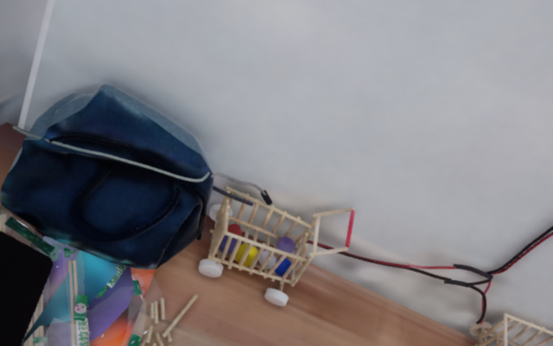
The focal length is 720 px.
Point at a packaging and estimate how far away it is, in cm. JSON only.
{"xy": [114, 323], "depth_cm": 83.9}
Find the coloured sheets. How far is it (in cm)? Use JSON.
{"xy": [99, 279], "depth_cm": 86.4}
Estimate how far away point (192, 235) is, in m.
0.89
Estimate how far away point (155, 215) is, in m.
0.84
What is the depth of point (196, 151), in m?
0.84
